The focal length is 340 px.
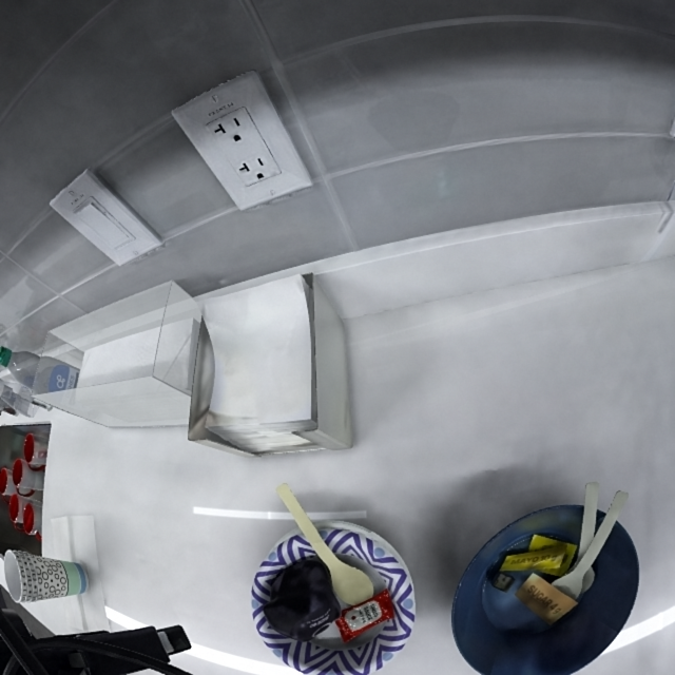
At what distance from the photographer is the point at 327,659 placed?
214 mm

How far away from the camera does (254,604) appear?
0.247 m

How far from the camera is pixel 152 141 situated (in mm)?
211

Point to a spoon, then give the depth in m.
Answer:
[344, 575], 0.268 m

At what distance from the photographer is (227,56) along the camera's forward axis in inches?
6.38

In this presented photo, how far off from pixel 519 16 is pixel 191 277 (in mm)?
404

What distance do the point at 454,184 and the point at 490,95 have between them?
3.63 inches

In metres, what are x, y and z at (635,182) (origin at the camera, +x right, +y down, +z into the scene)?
(0.323, -0.167, 0.241)

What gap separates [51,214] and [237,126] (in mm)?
228

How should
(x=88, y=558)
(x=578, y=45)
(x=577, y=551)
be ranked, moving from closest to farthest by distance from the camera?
1. (x=578, y=45)
2. (x=577, y=551)
3. (x=88, y=558)

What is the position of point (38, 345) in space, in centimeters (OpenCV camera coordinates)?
(-58.1, 1.5, 48.2)

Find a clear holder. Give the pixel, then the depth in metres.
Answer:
[179, 347], 0.329 metres

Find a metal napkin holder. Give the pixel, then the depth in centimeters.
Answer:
(329, 348), 35.0 centimeters

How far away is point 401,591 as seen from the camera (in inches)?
9.07

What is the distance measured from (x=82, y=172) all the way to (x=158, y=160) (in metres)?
0.076

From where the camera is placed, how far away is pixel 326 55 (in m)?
0.170

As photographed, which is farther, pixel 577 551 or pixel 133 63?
pixel 577 551

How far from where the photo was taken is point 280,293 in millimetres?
342

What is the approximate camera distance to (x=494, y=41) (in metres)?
0.152

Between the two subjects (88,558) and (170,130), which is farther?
(88,558)
